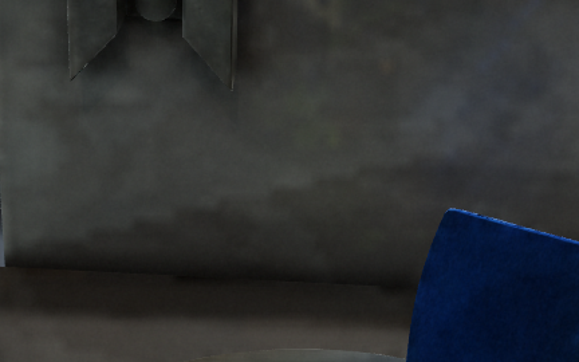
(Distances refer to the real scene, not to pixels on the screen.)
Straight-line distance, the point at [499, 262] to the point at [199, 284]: 11.1 cm.
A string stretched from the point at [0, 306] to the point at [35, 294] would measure 1.2 cm.
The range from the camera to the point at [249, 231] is 44.8 cm.
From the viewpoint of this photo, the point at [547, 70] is 42.1 cm away.
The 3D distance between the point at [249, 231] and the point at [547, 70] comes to 10.1 cm.
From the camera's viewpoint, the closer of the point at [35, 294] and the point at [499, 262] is the point at [499, 262].
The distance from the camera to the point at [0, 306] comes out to 43.5 cm.
